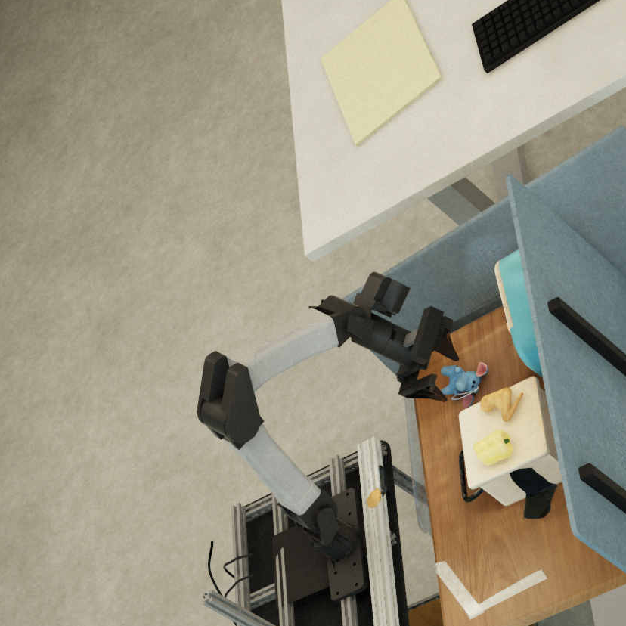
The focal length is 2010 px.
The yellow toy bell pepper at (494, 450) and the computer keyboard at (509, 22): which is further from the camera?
the computer keyboard
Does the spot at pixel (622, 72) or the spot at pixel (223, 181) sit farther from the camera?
the spot at pixel (223, 181)
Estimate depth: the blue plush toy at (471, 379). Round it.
3.4 m
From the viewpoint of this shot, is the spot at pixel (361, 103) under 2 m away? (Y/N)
N
